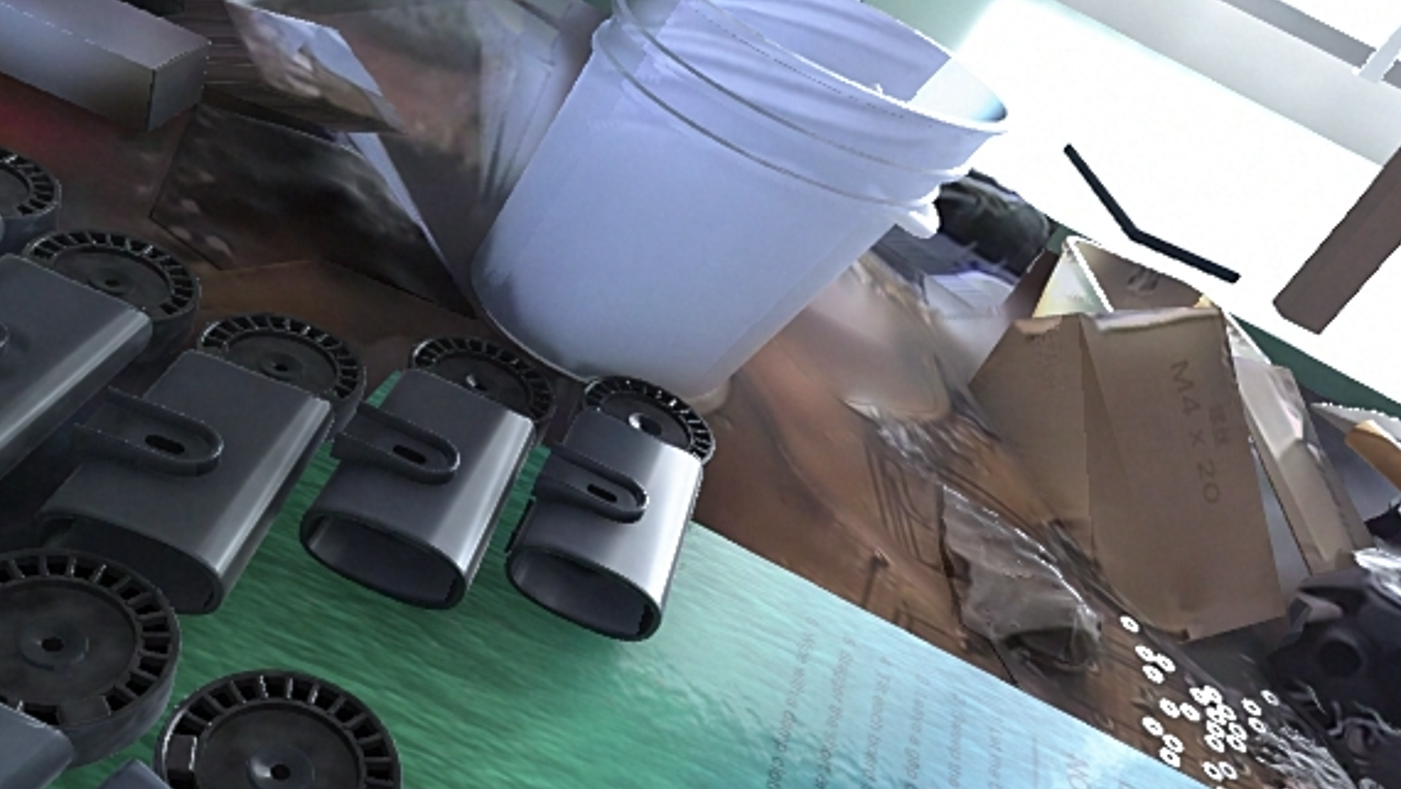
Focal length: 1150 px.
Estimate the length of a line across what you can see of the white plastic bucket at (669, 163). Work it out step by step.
Physical span ≈ 14.7 cm
Endpoints: (563, 106), (855, 262)
Span in pixels = √((855 − 563)² + (262 − 106)²) = 331 px
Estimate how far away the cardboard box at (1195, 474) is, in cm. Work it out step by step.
Physical span ≈ 18.8 cm
Endpoints: (1082, 312), (1282, 597)
Span in pixels = √((1282 − 1082)² + (597 − 312)²) = 348 px
Depth = focal length × physical span ÷ span in pixels = 1150 × 18.8 ÷ 348 = 62.1 cm
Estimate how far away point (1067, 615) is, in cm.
51.8
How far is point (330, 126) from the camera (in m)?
0.65
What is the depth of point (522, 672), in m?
0.39
